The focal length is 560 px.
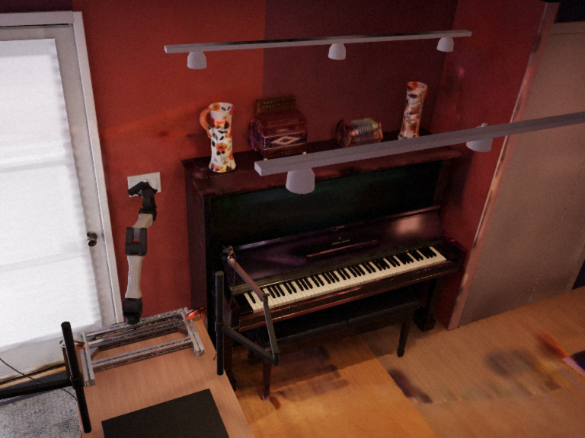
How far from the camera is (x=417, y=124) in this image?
10.807 ft

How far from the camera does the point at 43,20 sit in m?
2.365

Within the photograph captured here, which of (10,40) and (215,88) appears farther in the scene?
(215,88)

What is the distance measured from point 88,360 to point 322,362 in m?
1.614

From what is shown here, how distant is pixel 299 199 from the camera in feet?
9.767

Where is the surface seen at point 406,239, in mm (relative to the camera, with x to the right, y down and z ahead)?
(675, 120, 3313)

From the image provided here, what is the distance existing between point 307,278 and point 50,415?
1.611 m

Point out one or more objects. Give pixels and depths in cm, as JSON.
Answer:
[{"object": "floral vase", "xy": [223, 154], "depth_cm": 284.8}, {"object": "button accordion", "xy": [279, 128], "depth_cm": 294.7}, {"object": "piano", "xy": [287, 255], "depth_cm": 303.5}]

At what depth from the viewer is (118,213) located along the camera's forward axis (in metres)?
3.014

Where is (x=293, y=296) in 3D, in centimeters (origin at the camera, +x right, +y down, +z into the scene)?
(0.6, 40.8, 295.2)

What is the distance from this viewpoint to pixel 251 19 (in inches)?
108.83

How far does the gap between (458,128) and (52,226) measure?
2.392 m

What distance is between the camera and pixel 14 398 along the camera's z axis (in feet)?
10.414

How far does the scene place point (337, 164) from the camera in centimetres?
304.2

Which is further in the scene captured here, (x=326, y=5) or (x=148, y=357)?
(x=326, y=5)

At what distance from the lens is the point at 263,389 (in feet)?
10.682

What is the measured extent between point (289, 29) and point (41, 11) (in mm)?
1167

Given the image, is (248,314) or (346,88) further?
(346,88)
